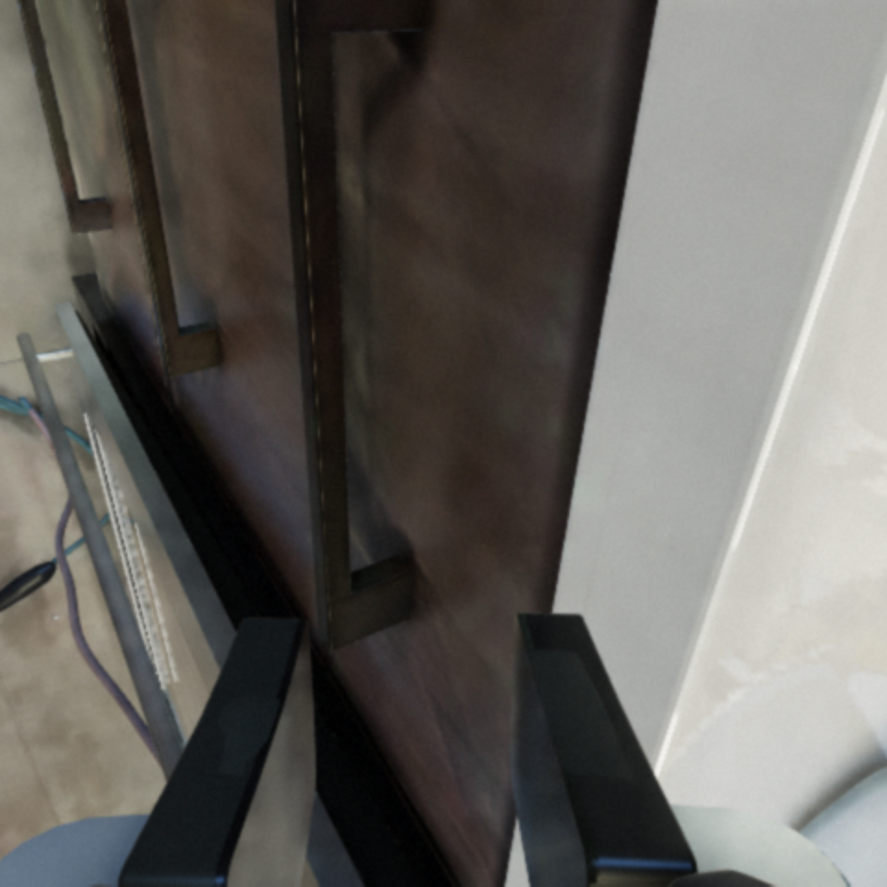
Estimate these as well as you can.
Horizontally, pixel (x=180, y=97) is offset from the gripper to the left.
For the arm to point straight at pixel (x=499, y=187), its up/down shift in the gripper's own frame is 6.3 cm up.
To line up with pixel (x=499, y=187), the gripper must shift right.
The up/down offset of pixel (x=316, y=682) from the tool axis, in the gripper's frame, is 17.7 cm down.
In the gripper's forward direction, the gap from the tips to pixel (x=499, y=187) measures 9.8 cm.
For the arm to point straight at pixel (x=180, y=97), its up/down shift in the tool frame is 11.9 cm up.
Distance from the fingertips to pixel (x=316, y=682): 34.6 cm.
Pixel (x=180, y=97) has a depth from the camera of 36.3 cm.
